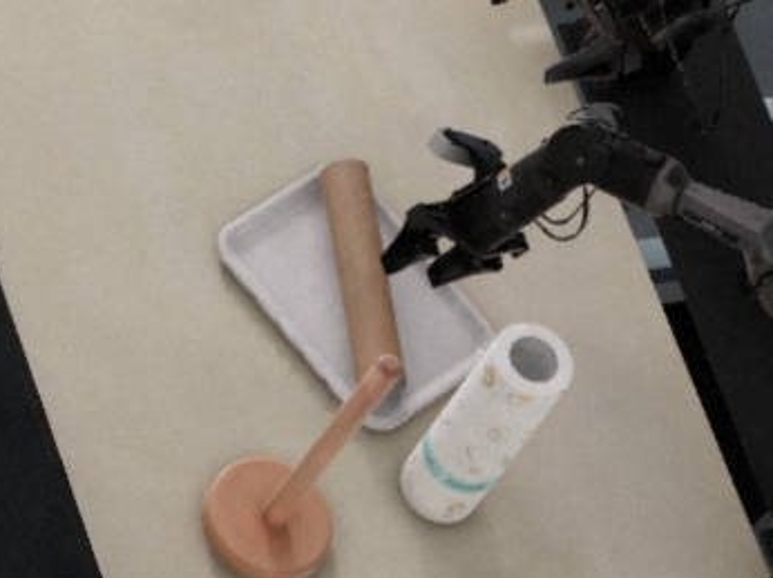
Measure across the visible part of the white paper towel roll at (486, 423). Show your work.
Real size ≈ 8.2 cm
Edges: (451, 397), (520, 448)
Size in the image = √((520 - 451)² + (448 - 397)²) = 86 px
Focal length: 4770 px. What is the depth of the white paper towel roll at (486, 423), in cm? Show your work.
Distance from the camera = focal length · real size / size in the image = 4770 · 8.2 / 86 = 454.8 cm
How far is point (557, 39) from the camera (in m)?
5.97
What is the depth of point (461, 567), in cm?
462.7
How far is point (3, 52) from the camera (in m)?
4.74
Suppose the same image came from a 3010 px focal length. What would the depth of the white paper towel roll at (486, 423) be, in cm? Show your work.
Distance from the camera = focal length · real size / size in the image = 3010 · 8.2 / 86 = 287.0 cm
